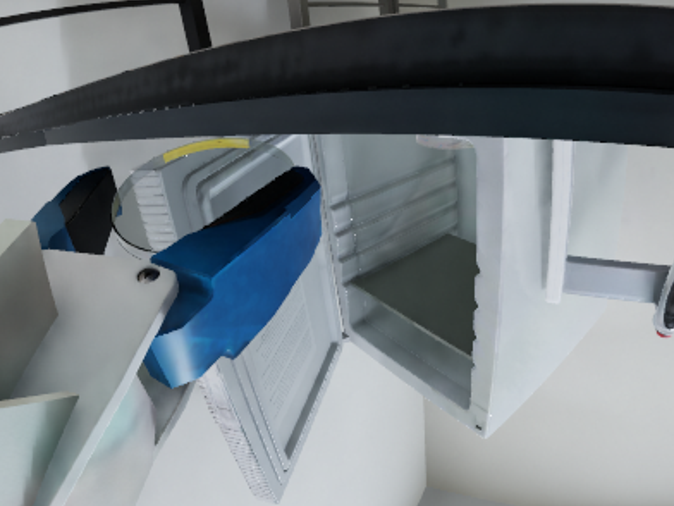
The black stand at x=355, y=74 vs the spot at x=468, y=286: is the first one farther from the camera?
no
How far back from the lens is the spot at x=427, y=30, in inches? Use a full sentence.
Measured from the camera, the spot at x=427, y=30 is 2.3 in away.
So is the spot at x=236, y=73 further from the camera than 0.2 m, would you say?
no
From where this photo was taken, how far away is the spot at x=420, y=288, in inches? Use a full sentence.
The spot at x=420, y=288 is at a depth of 26.4 in.
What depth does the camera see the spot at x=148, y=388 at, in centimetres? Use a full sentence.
The depth of the spot at x=148, y=388 is 12.0 cm.
